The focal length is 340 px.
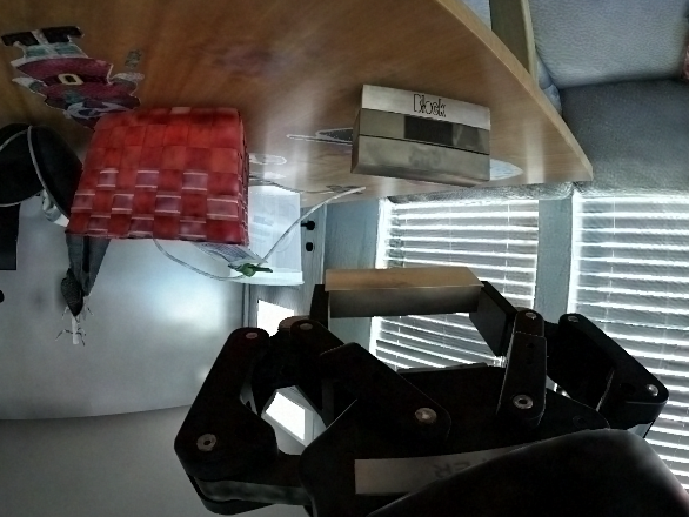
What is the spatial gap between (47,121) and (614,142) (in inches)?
51.22

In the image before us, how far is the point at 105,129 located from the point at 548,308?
1.39 m

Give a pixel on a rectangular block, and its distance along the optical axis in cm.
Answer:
[365,287], 15.0 cm

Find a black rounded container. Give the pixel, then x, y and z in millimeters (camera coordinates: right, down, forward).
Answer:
(4, 168), at (-326, -88, 198)

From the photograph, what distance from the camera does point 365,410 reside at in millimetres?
78

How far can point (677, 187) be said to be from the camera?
2.239ft

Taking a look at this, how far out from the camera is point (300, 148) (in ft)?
0.94

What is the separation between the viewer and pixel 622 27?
1.591 feet

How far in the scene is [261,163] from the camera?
1.118 ft

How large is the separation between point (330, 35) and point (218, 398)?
138mm

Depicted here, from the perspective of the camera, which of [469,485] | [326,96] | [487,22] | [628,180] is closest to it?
[469,485]

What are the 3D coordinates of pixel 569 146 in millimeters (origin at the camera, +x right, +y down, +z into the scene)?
(167, -83, 203)

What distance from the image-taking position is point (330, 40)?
0.403 ft

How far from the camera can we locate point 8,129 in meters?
0.15

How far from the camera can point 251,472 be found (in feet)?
0.21

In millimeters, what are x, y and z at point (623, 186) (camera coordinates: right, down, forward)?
(920, -239, 830)

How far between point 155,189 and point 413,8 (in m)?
0.17

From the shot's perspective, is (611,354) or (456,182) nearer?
(611,354)

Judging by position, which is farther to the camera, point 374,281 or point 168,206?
point 168,206

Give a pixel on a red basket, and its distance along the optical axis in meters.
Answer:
(131,197), 0.181 meters
